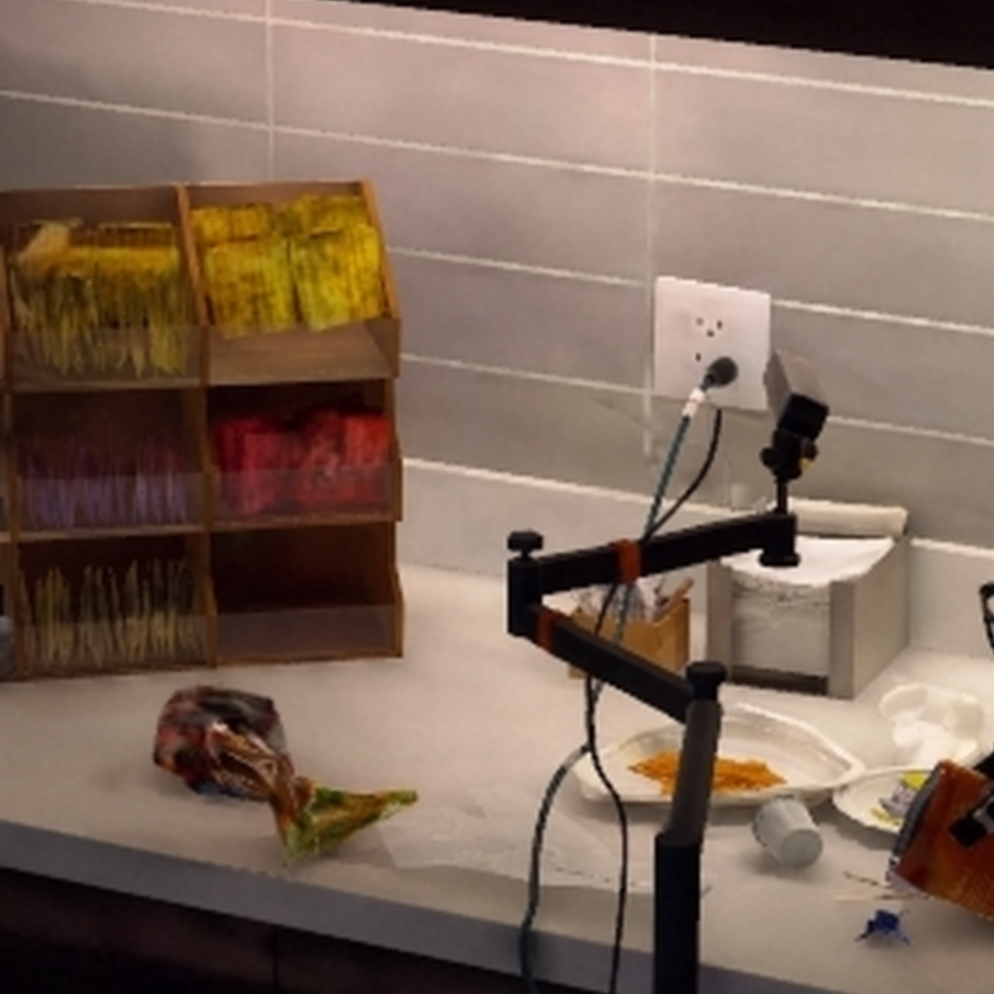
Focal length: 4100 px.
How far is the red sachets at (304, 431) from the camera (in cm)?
369.7
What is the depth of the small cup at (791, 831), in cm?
331.2
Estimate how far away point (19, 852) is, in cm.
328.6
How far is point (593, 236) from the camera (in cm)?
379.7
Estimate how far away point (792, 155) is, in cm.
369.3
